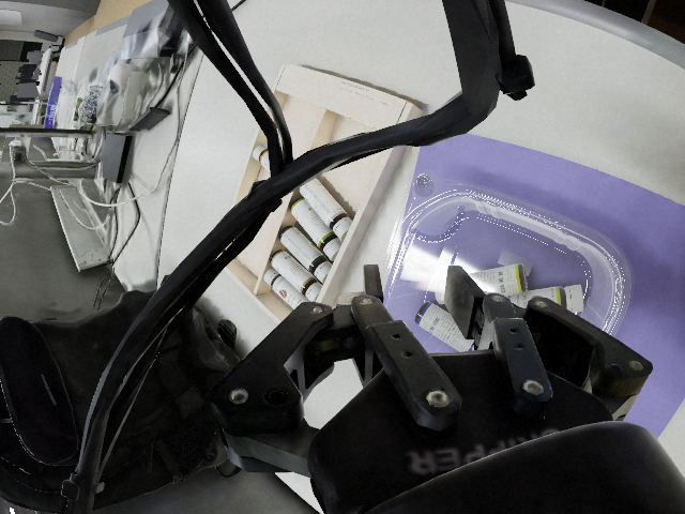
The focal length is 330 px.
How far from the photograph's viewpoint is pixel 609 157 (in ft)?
0.661

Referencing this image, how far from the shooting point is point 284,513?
0.437 m

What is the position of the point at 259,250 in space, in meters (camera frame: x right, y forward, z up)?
(-0.110, 0.432, 0.009)

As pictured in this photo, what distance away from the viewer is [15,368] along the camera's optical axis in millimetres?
273

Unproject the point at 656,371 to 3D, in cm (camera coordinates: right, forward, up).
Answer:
(27.2, 18.6, -9.9)

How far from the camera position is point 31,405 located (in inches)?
10.03

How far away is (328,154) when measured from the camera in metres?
0.069

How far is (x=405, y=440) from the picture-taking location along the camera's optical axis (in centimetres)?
6.6

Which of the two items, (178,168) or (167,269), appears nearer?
(178,168)

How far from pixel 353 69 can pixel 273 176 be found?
0.314m

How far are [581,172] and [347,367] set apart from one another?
1.031ft

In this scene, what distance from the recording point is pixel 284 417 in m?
0.072

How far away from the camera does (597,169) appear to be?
209 mm

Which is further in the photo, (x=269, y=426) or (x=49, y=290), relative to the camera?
(x=49, y=290)

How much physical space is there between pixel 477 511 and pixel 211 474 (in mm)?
597

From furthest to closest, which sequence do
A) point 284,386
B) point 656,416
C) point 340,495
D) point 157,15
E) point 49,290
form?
1. point 49,290
2. point 157,15
3. point 656,416
4. point 284,386
5. point 340,495

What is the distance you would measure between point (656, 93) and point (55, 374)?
748 mm

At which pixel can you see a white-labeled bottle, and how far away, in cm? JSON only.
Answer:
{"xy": [330, 213], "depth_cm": 33.1}
